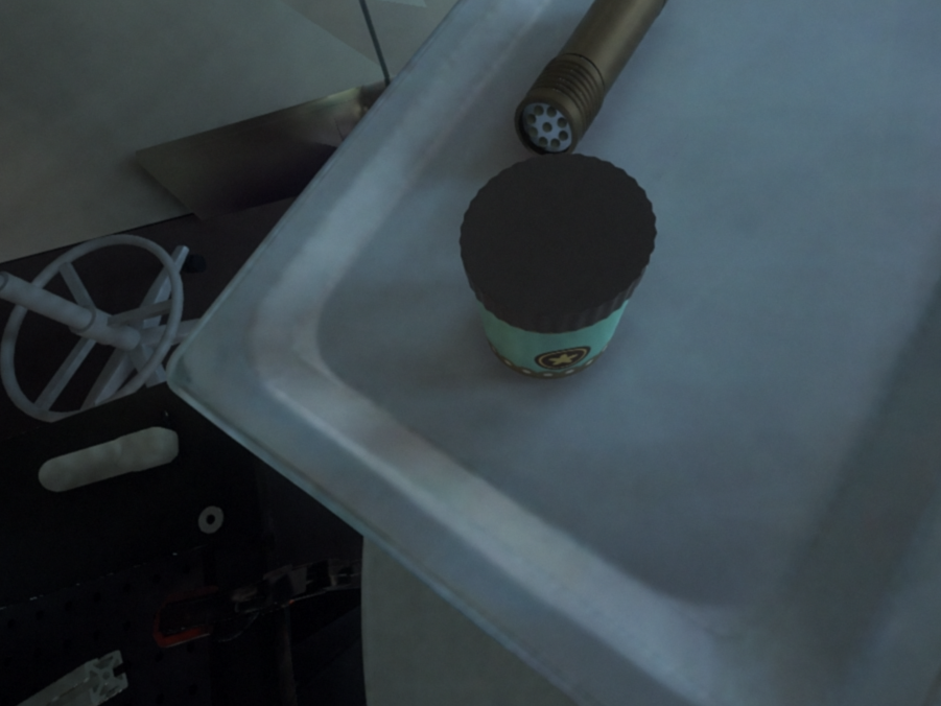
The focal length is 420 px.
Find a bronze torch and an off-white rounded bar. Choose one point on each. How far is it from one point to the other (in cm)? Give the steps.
Bronze torch: pixel (570, 96), depth ≈ 15.0 cm
Off-white rounded bar: pixel (138, 447), depth ≈ 32.2 cm
Gap in the image plane ≈ 32.4 cm
Depth gap = 32.2 − 15.0 = 17.2 cm
Straight-line distance = √(gap in the image plane² + depth gap²) = √(32.4² + 17.2²) = 36.7 cm
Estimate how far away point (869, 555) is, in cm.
11.4
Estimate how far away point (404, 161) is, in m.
0.187
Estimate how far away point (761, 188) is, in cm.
15.5
